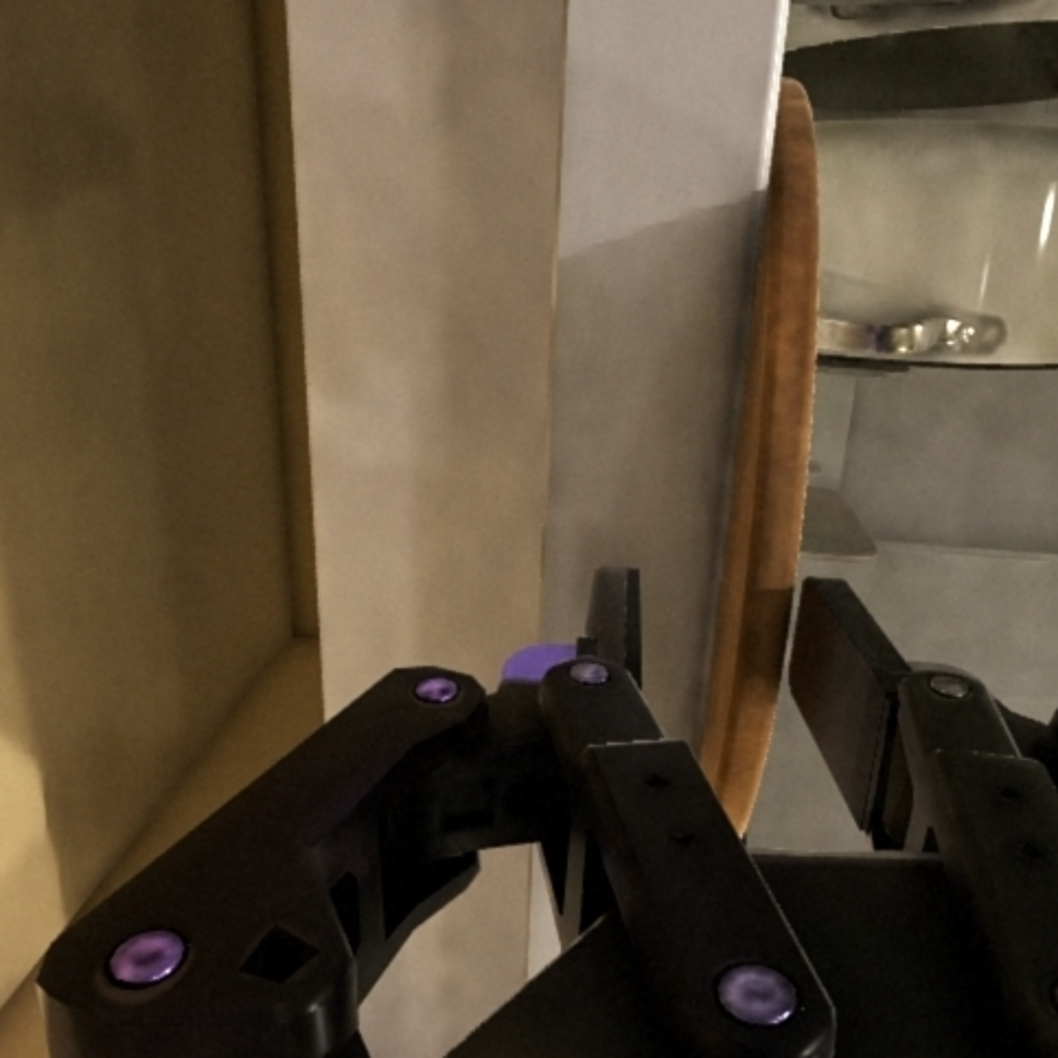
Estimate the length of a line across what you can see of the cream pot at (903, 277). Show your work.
True span ≈ 12.4 cm
Edges: (968, 369), (975, 120)
Span in the image = √((975 − 968)² + (369 − 120)²) = 249 px
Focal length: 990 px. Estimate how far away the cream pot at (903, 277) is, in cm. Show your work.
Distance = focal length × true span / span in the image = 990 × 12.4 / 249 = 49.3 cm
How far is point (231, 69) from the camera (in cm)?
37.0
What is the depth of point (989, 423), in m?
0.85
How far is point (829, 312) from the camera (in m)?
0.54
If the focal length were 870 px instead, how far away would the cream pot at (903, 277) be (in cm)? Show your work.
Distance = focal length × true span / span in the image = 870 × 12.4 / 249 = 43.3 cm
